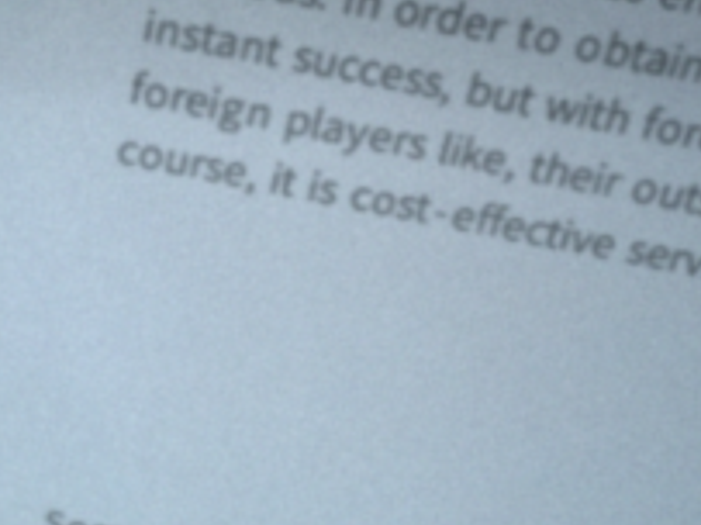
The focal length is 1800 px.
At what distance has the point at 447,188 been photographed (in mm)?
154

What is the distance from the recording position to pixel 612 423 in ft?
0.54

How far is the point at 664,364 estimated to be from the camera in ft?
0.53

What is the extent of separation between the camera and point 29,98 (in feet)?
0.49

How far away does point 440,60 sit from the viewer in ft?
0.49
